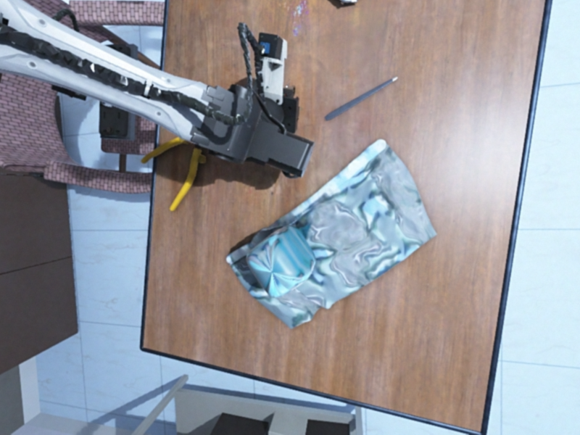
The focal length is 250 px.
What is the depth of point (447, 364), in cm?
47.1
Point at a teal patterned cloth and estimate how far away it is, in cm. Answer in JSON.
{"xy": [307, 246], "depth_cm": 48.1}
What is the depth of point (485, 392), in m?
0.460
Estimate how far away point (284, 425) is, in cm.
120.0
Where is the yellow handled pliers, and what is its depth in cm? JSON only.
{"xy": [197, 158], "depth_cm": 53.8}
